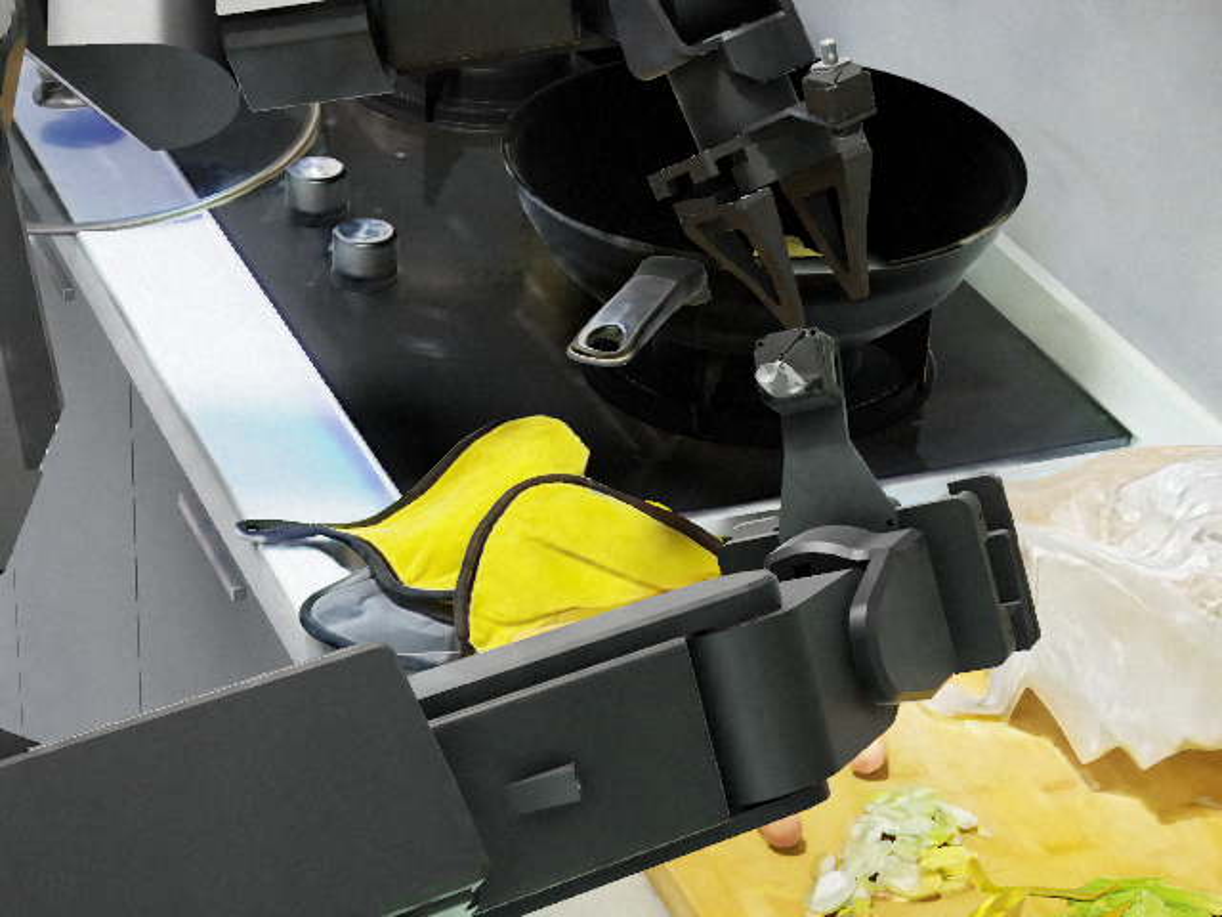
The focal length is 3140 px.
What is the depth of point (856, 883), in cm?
145.4
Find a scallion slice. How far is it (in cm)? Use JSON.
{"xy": [837, 883], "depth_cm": 145.5}
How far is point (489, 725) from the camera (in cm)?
97.1
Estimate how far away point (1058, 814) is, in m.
1.53
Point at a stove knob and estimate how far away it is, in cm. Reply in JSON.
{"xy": [375, 268], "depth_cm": 200.3}
